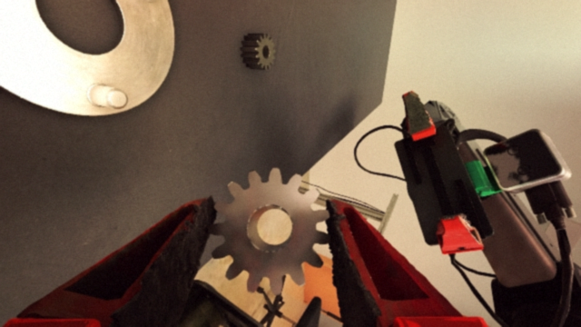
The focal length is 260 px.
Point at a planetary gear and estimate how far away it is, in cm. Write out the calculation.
Location: (243, 247)
Edges: (264, 182), (278, 295)
Span in pixels = √((278 - 264)² + (295 - 182)²) = 114 px
Real span ≈ 3.7 cm
Distance = focal length · real span / span in pixels = 260 · 3.7 / 114 = 8.4 cm
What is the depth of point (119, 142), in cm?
21.9
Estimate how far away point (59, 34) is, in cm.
17.1
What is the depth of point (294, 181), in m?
0.090
